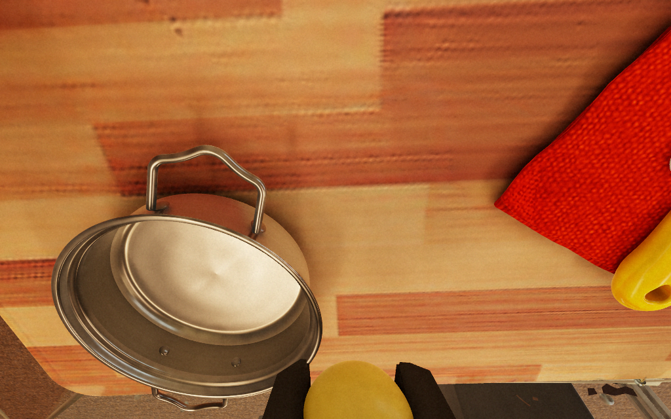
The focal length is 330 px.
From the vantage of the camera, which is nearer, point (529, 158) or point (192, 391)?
point (529, 158)

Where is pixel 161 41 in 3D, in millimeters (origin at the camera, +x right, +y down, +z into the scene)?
(-55, -53, 103)

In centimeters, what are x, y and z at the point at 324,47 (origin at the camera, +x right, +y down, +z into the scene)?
(-0.4, -5.2, 10.4)

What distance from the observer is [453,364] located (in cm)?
18.6

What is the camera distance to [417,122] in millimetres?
116

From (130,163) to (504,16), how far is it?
5.44 inches

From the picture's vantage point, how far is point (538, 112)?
0.114 metres

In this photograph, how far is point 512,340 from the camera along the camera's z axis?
0.175 m

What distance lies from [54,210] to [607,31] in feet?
0.691

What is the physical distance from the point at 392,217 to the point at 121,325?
12.7 centimetres

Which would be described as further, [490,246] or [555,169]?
[490,246]

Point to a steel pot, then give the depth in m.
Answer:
[202, 321], 0.164 m

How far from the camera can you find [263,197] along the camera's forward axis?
0.330 ft

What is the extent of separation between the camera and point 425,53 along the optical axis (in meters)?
0.105

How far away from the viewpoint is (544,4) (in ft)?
0.321

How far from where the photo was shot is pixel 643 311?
0.164m

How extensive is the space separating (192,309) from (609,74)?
19.3cm

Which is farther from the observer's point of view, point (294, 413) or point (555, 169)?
point (555, 169)
